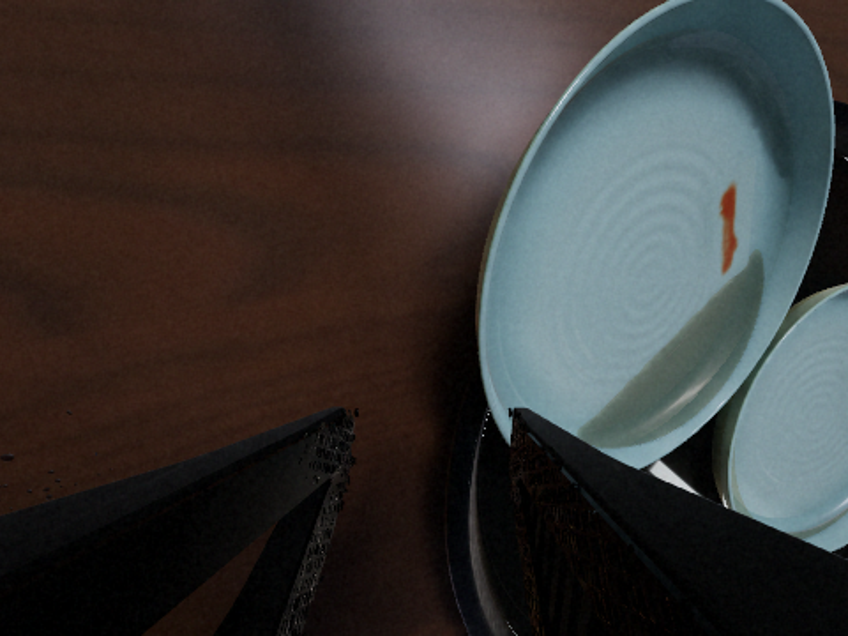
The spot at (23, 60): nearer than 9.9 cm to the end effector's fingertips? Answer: no
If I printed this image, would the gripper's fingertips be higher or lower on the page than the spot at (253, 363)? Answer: lower
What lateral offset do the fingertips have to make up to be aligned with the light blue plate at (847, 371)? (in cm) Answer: right 25.6 cm
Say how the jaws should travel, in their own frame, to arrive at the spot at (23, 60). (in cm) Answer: left 12.5 cm, then up 9.4 cm, then forward 5.0 cm
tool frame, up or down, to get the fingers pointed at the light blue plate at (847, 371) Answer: down
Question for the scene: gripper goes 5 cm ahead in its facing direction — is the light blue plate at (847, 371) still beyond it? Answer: yes
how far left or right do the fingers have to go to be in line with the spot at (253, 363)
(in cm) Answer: left 7.5 cm
